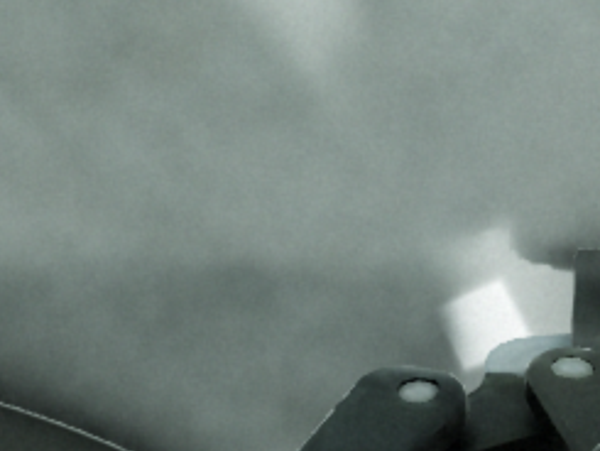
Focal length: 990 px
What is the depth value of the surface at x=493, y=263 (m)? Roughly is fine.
I'd say 0.16 m.
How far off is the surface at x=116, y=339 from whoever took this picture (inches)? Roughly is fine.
About 7 in.
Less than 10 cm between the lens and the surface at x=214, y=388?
No
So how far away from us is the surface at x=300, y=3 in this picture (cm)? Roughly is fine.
15 cm.
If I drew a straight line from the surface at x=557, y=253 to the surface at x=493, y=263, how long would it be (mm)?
Best guess: 11 mm.
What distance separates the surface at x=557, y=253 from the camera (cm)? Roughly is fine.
16 cm.
